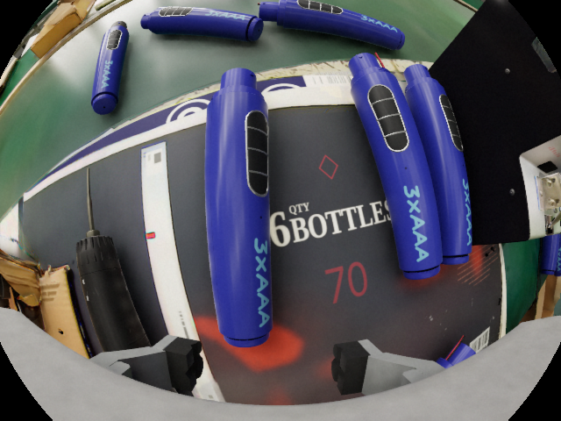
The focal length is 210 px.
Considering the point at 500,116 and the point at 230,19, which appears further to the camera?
the point at 230,19

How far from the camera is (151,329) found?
4.89 inches

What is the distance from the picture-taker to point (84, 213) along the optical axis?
13.4 centimetres

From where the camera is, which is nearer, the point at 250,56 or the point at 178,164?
the point at 178,164

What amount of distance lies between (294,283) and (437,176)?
128 mm

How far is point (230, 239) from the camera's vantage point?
10.1 cm

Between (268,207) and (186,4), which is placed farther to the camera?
(186,4)

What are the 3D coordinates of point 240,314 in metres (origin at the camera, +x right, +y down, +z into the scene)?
(-0.020, 0.052, 0.097)

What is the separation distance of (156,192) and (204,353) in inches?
4.87

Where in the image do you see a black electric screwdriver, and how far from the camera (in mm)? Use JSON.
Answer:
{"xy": [102, 279], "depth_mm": 98}

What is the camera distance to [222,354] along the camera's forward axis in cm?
12.4

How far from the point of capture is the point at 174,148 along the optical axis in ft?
0.479

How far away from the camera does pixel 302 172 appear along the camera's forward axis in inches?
5.79

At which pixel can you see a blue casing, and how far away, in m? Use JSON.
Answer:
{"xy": [216, 29], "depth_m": 0.160}

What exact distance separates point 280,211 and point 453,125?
150mm

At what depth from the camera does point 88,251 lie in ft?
0.320

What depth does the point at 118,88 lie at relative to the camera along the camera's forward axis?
0.511 feet

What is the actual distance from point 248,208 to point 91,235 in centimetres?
11.9

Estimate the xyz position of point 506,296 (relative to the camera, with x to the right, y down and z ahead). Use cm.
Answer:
(27.0, 10.3, 13.6)
